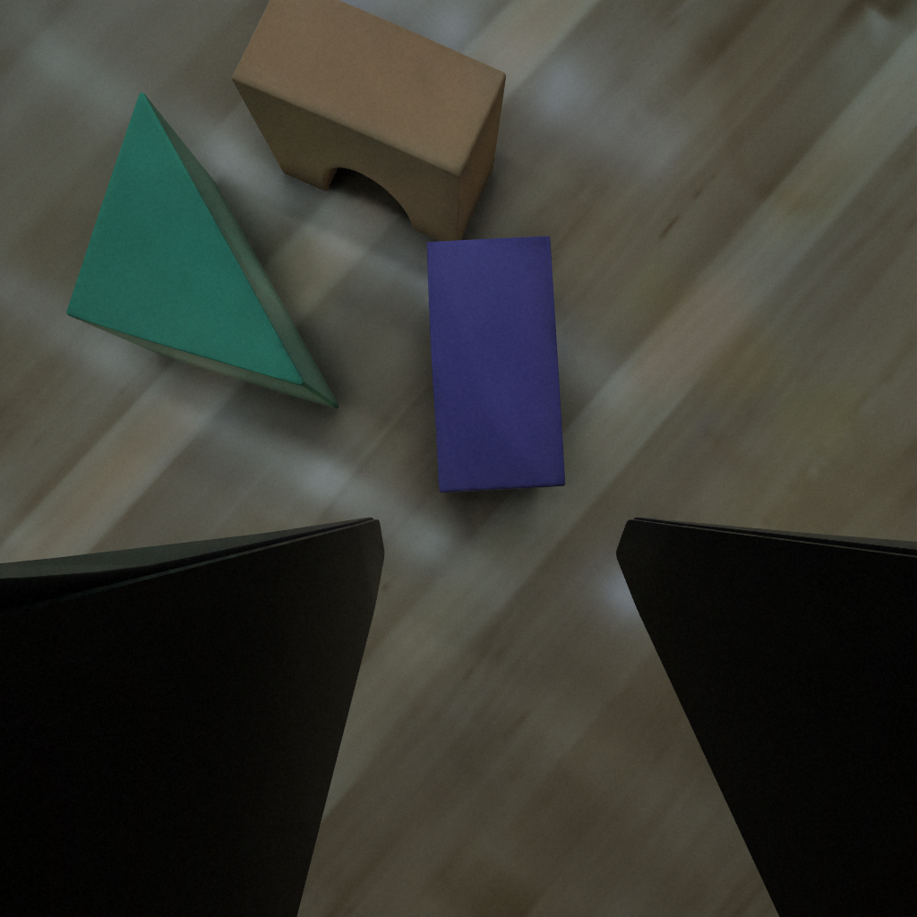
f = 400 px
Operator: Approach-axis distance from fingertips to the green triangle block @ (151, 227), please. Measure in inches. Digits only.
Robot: 3.0
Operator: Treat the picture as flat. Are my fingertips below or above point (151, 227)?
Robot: below
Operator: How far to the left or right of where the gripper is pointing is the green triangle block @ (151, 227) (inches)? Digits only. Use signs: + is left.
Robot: +4.0
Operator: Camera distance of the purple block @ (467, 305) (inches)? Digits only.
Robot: 4.7
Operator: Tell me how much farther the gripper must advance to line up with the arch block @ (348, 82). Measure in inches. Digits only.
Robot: 4.1
